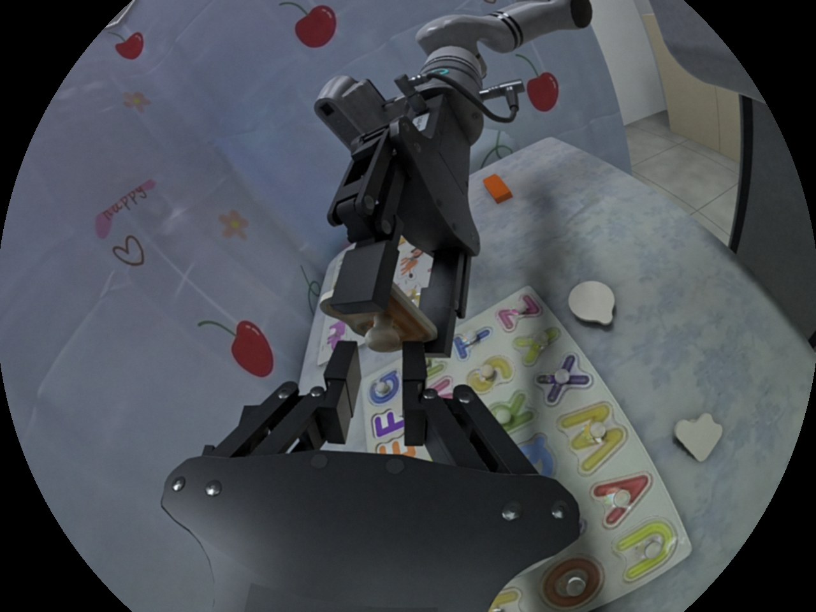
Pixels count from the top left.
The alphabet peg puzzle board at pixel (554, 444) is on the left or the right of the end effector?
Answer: right
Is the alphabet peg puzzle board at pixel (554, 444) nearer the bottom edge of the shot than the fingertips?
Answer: yes
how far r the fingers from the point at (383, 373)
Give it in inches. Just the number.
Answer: 9.1
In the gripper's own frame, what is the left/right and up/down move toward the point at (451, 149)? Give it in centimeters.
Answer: right by 3.3, then up by 8.0
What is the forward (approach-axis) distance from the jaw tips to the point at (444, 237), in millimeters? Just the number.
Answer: 47
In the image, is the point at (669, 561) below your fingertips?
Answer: yes
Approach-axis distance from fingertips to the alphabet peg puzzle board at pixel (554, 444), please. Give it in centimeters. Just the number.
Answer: 3.0
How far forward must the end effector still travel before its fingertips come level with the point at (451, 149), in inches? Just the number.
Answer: 2.9
